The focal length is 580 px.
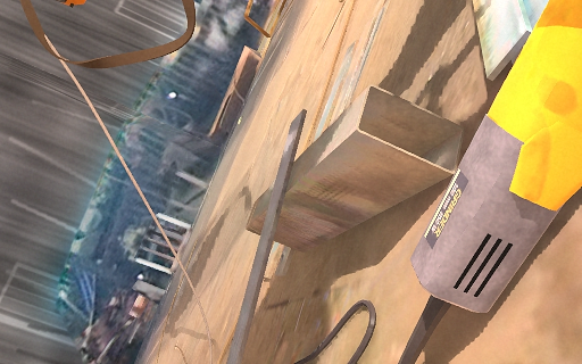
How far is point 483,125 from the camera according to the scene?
0.33m

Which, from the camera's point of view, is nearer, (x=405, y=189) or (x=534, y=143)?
(x=534, y=143)

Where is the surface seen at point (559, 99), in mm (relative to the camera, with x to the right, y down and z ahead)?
(137, -42, 294)

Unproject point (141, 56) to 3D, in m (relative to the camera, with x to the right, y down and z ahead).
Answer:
(-0.297, -0.249, 1.147)

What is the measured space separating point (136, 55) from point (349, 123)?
2.559 ft

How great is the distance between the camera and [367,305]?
522 mm

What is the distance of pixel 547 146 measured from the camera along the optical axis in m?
0.30

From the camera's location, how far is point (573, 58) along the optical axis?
288mm

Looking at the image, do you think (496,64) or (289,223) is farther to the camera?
(289,223)

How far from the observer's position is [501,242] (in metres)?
0.33

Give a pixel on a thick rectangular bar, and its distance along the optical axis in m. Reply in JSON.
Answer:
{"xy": [358, 185], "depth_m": 0.552}

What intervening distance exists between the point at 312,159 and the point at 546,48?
0.29m

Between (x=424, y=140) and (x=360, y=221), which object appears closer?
(x=424, y=140)

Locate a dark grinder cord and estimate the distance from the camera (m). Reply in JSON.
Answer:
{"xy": [437, 312], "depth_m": 0.365}

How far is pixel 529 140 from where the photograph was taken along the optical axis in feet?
0.99

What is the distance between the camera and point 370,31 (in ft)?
3.20

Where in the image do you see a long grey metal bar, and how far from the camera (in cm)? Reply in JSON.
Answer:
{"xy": [282, 187], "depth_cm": 62.8}

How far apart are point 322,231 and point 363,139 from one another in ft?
0.85

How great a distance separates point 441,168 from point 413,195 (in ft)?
0.22

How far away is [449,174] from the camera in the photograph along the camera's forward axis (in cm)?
47.6
